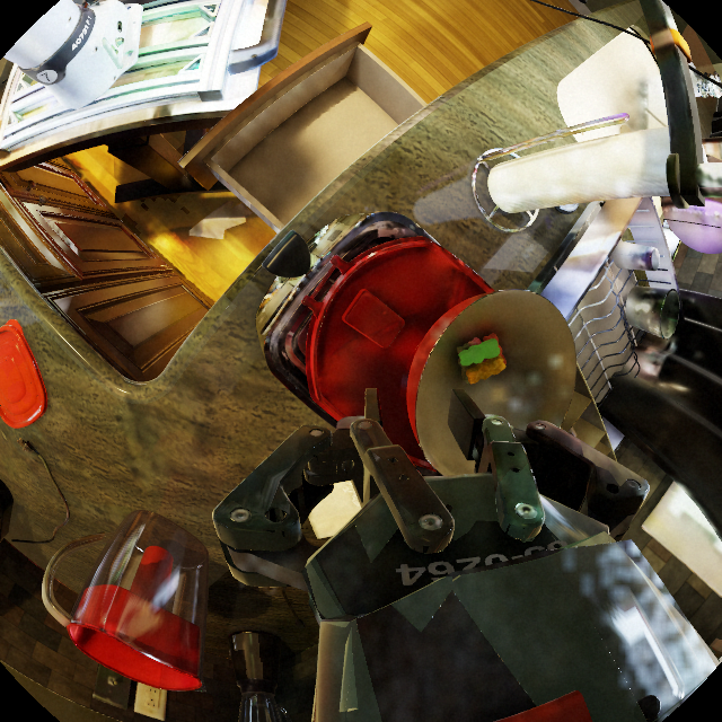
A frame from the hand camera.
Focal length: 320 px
the cabinet door seen at (106, 236) ↔ the green gummy sweet seen at (474, 355) distance: 1002 millimeters
the paper towel roll seen at (561, 172) ↔ the pitcher seen at (165, 606) distance: 684 millimeters
point (325, 514) ↔ the orange gummy sweet seen at (495, 366) distance: 390 millimeters
